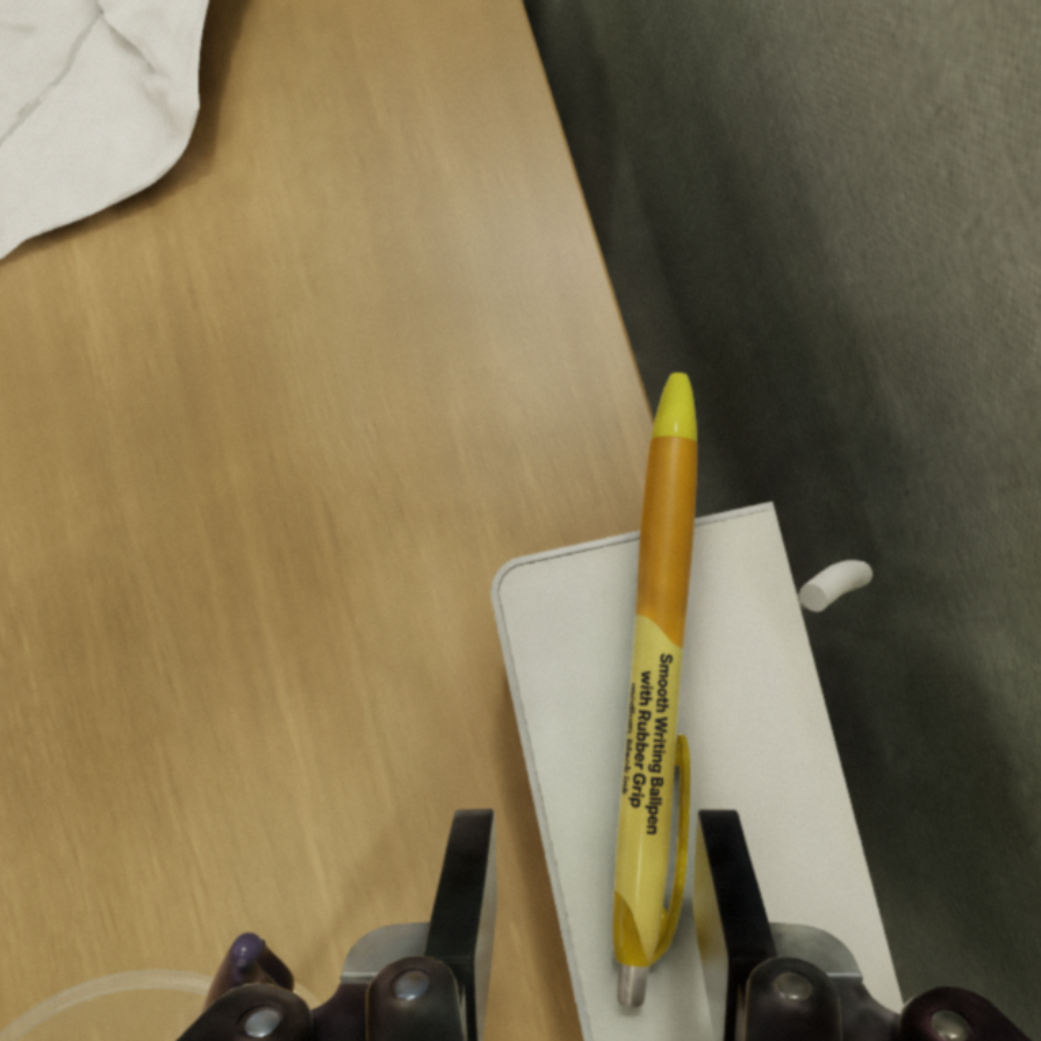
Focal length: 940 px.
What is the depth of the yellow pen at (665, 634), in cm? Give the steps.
Physical span ≈ 13.7 cm
Edges: (641, 1005), (683, 374)
Span in the image = √((683 - 641)² + (1005 - 374)²) = 632 px
Distance = focal length · physical span / span in the image = 940 · 13.7 / 632 = 20.4 cm
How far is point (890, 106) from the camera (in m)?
0.28
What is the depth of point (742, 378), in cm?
48.4
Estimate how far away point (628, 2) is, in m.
0.50
